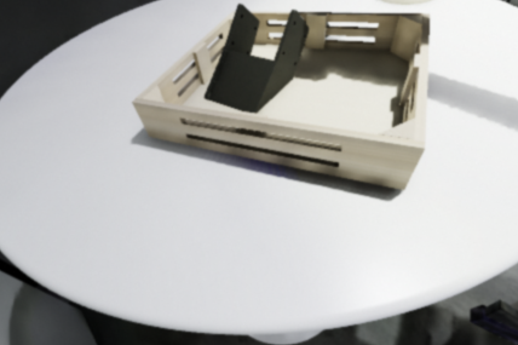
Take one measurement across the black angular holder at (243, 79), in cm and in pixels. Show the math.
True size ≈ 10.4 cm
Edge pixels: (225, 45), (295, 71)
Size in pixels = √((295 - 225)² + (71 - 45)²) = 75 px
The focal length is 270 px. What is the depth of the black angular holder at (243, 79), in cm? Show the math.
Distance = focal length · true size / size in pixels = 270 · 10.4 / 75 = 37.4 cm
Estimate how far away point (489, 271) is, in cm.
19.8
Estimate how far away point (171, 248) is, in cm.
24.1
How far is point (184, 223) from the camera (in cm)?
25.7
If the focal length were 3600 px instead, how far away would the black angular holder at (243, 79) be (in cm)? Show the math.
Distance = focal length · true size / size in pixels = 3600 · 10.4 / 75 = 499.2 cm
